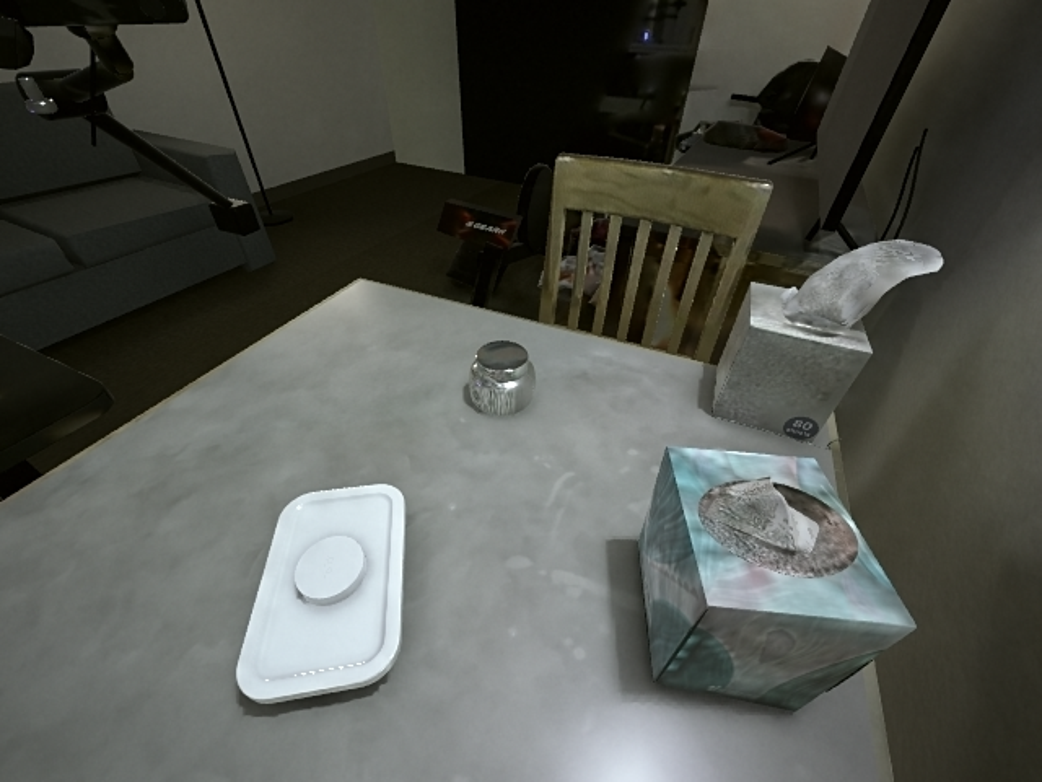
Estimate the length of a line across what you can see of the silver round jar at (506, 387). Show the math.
Actual span ≈ 7.9 cm
Edge pixels: (468, 389), (535, 387)
Span in pixels = √((535 − 468)² + (389 − 387)²) = 67 px
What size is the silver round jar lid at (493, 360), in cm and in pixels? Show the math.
Actual span ≈ 5.9 cm
Edge pixels: (475, 360), (527, 360)
Span in pixels = 527 − 475 = 52 px
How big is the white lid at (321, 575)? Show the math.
Actual span ≈ 16.0 cm
Edge pixels: (317, 695), (324, 490)
Span in pixels = √((324 − 317)² + (695 − 490)²) = 205 px
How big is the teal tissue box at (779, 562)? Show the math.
Actual span ≈ 17.0 cm
Edge pixels: (767, 705), (788, 456)
Span in pixels = √((788 − 767)² + (705 − 456)²) = 250 px
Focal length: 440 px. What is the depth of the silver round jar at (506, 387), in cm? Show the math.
Depth = focal length × actual span / span in pixels = 440 × 7.9 / 67 = 51.9 cm
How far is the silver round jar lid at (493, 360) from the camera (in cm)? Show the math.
Depth = focal length × actual span / span in pixels = 440 × 5.9 / 52 = 49.9 cm
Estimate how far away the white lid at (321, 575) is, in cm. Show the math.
Depth = focal length × actual span / span in pixels = 440 × 16.0 / 205 = 34.3 cm
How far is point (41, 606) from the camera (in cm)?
34.5
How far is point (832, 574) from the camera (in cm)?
24.3
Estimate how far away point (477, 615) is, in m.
0.348
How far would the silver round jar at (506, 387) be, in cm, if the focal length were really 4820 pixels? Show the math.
Depth = focal length × actual span / span in pixels = 4820 × 7.9 / 67 = 568.3 cm
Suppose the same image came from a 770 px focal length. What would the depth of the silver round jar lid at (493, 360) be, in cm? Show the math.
Depth = focal length × actual span / span in pixels = 770 × 5.9 / 52 = 87.4 cm
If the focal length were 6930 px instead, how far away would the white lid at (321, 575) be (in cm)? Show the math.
Depth = focal length × actual span / span in pixels = 6930 × 16.0 / 205 = 540.9 cm
